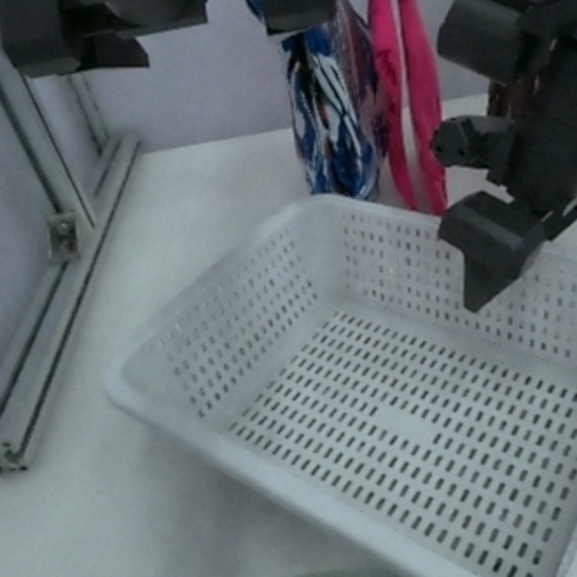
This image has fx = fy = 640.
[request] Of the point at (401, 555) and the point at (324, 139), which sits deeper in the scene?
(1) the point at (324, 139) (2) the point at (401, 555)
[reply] 1
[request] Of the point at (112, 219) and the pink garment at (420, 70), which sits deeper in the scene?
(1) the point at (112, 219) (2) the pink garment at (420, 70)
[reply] 1
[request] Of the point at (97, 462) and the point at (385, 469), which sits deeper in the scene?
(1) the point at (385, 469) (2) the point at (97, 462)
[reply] 2
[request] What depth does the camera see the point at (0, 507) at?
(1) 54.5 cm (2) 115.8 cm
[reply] 1
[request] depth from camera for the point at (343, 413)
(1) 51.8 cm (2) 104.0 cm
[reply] 1
